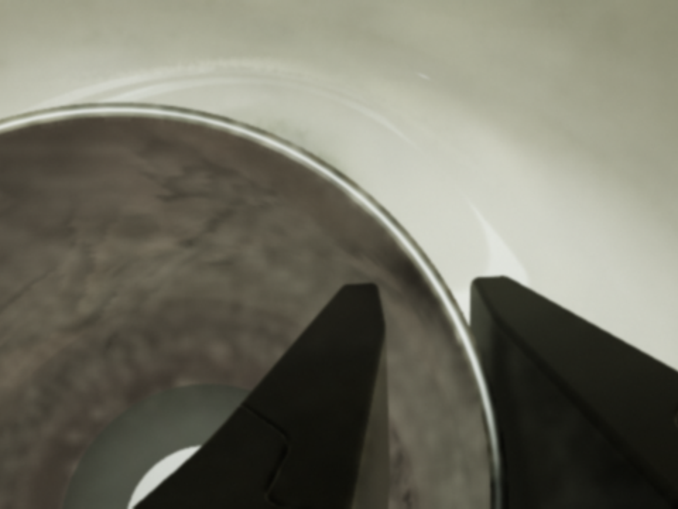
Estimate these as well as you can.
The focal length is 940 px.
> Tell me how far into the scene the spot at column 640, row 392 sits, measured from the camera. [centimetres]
About 7 centimetres from the camera.
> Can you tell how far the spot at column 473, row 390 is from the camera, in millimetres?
The spot at column 473, row 390 sits about 92 millimetres away.
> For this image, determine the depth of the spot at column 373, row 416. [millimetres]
It's 78 millimetres away.
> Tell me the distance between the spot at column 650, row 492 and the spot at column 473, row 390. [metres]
It comes to 0.03 metres.
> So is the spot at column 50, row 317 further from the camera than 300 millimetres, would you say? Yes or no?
No
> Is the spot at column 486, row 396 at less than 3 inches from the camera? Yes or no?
No
